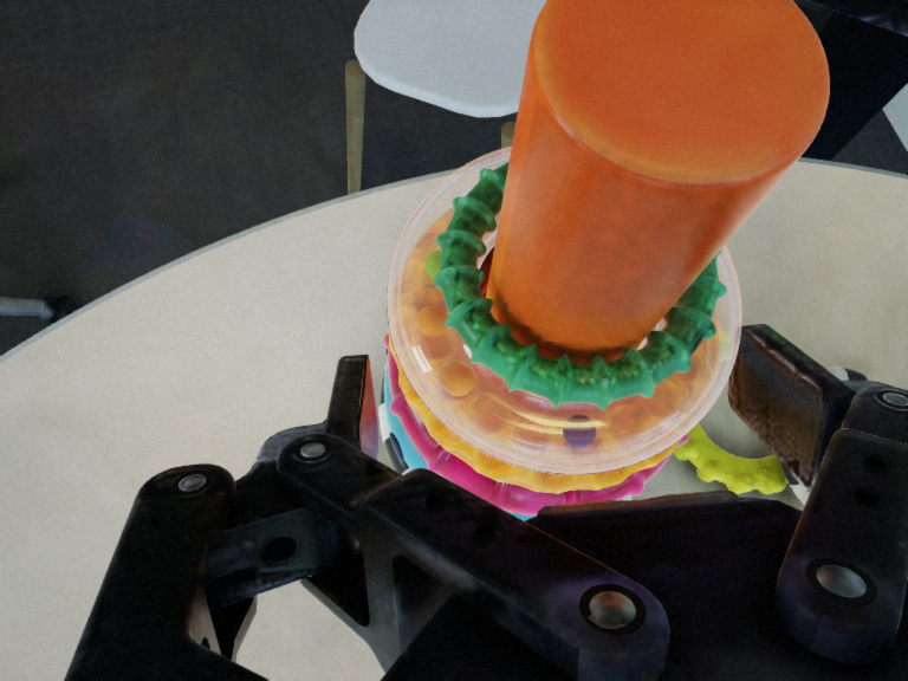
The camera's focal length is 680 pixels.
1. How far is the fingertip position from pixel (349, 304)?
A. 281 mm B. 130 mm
B. 130 mm
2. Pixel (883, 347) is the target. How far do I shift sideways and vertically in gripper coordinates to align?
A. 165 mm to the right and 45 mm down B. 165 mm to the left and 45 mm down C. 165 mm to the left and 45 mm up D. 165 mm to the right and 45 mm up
A. 165 mm to the right and 45 mm down
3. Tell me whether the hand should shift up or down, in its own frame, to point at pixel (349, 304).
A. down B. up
A. down
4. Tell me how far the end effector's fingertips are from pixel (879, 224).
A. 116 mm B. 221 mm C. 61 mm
B. 221 mm
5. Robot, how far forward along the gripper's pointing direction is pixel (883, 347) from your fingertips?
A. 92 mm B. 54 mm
A. 92 mm
